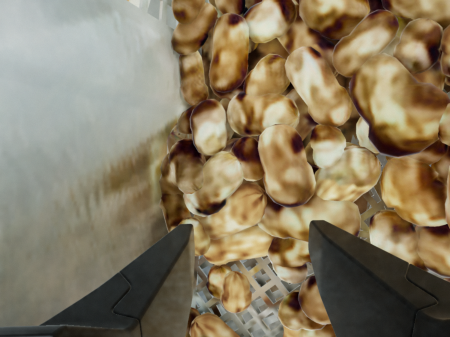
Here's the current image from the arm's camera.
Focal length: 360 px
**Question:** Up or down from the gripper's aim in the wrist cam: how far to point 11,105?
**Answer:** Should be 35 mm up.

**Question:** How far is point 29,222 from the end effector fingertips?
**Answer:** 90 mm in a straight line.

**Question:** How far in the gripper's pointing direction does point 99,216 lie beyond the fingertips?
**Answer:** Point 99,216: 63 mm.

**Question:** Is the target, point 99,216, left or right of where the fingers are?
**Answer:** That's left.

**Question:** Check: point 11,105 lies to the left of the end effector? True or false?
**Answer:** true

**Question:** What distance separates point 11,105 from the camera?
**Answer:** 129 mm or so.

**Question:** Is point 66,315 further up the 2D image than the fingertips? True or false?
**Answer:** False.

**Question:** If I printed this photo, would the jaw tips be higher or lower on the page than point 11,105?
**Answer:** In the photo, the jaw tips appear lower than point 11,105.

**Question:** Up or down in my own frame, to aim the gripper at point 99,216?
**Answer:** It's down in the gripper's frame.

